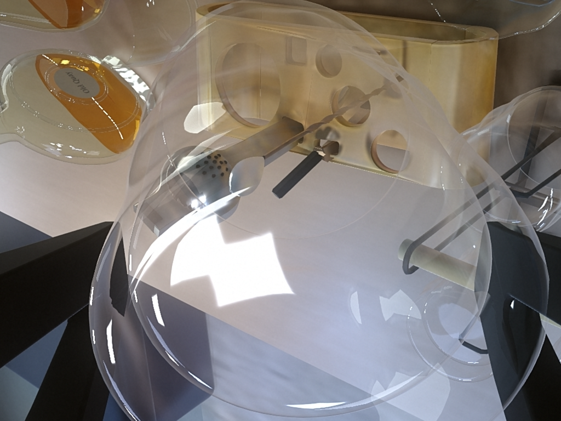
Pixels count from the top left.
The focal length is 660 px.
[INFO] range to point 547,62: 46.6 centimeters.
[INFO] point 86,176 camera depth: 93.1 centimeters.
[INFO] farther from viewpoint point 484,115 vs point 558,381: Point 484,115.
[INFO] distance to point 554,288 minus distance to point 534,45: -38.2 centimeters.
